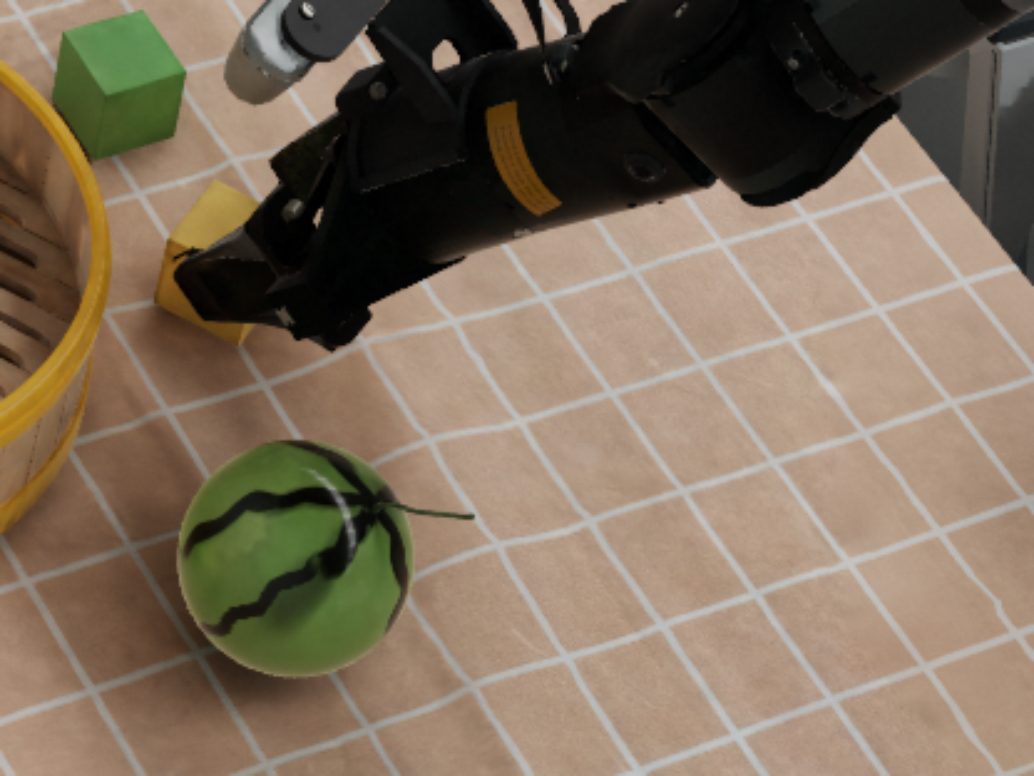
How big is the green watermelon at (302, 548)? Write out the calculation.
Actual size ≈ 7.6 cm
Opposite edges: (225, 653), (367, 462)
Size in the image = √((367 - 225)² + (653 - 462)²) = 238 px
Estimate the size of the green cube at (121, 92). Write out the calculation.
Actual size ≈ 4.9 cm
Opposite edges: (100, 20), (138, 148)
Size in the image = √((138 - 100)² + (148 - 20)²) = 134 px
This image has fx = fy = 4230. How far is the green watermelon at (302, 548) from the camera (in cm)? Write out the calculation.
Distance = focal length × actual size / size in the image = 4230 × 7.6 / 238 = 135.1 cm
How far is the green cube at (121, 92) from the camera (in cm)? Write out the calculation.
Distance = focal length × actual size / size in the image = 4230 × 4.9 / 134 = 154.7 cm
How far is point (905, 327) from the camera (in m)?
1.540
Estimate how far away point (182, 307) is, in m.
1.480
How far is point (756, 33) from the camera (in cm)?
126.2
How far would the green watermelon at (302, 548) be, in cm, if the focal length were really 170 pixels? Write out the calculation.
Distance = focal length × actual size / size in the image = 170 × 7.6 / 238 = 5.4 cm
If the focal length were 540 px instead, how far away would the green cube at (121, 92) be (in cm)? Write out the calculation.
Distance = focal length × actual size / size in the image = 540 × 4.9 / 134 = 19.7 cm
